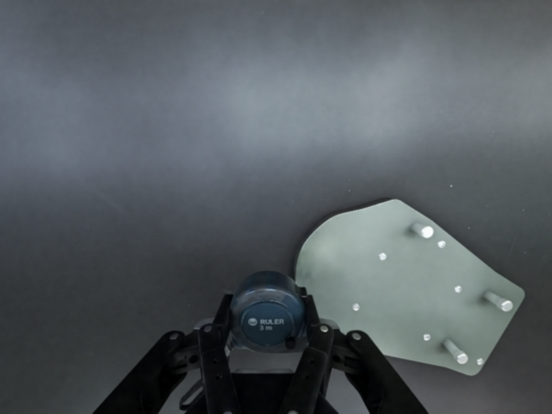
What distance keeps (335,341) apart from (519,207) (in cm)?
30.2

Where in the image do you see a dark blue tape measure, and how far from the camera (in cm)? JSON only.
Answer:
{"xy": [279, 299], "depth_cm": 15.3}

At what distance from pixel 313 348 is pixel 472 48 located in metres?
0.33

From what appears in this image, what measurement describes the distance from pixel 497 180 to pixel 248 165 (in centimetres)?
29.8

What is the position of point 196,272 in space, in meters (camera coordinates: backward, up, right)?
(-0.258, -0.081, -0.098)

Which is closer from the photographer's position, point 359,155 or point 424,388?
point 359,155

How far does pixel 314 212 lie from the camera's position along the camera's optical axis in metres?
0.25

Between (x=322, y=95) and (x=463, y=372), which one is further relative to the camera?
(x=463, y=372)

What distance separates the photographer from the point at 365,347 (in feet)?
0.39

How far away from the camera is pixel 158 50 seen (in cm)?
21.8

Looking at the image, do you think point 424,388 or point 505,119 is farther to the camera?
point 424,388

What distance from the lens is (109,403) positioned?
0.295ft

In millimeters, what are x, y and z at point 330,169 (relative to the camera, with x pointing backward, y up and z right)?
(-243, 44, 63)

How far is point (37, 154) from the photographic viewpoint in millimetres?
231

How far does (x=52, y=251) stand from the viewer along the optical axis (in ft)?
0.82

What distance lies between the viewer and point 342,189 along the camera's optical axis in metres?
0.25

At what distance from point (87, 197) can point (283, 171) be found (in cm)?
22.5

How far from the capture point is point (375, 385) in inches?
4.04
